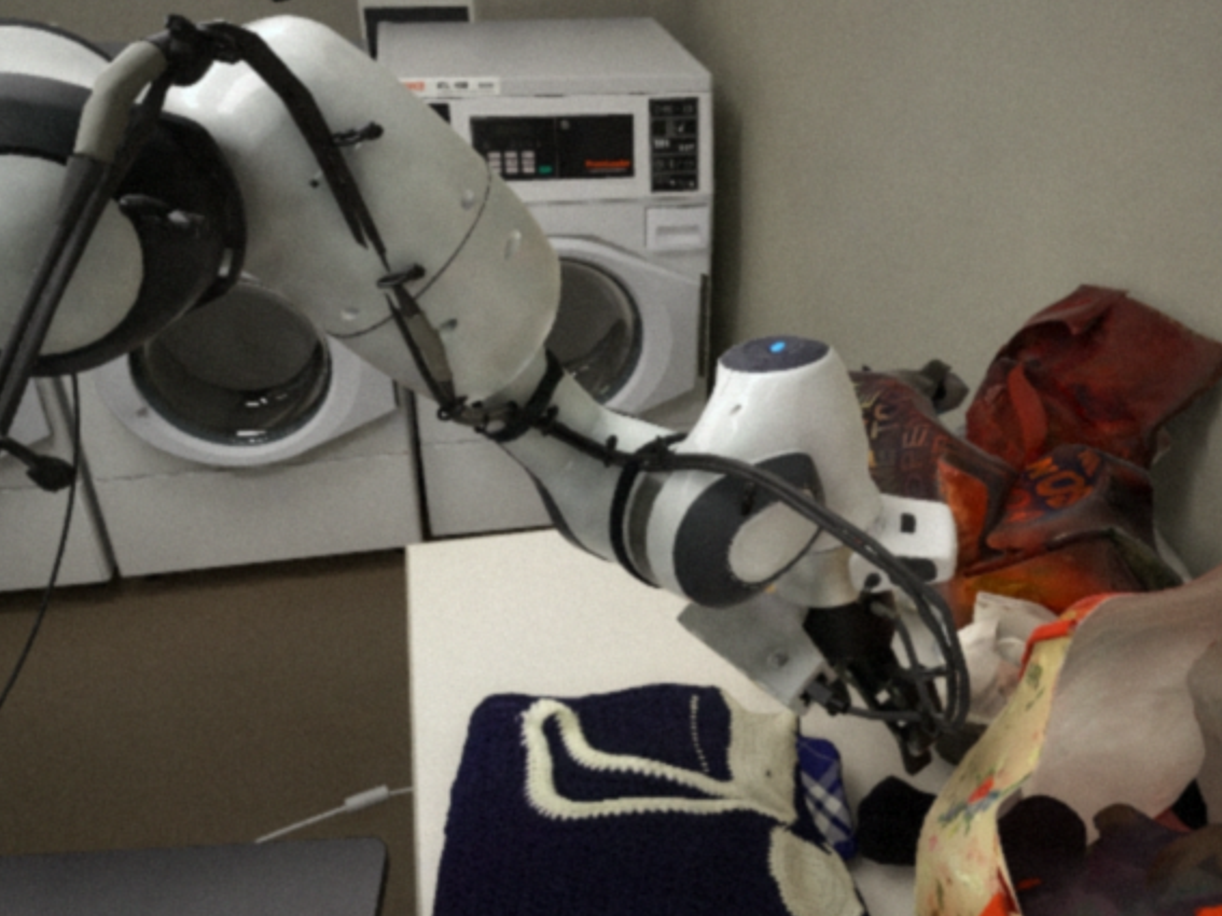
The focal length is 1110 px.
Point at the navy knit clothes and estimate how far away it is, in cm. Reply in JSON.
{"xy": [673, 854], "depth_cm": 77.5}
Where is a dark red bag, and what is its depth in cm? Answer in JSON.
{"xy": [1108, 339], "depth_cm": 111.9}
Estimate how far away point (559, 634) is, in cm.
112.8
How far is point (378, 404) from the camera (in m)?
2.453
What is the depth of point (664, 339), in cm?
253.7
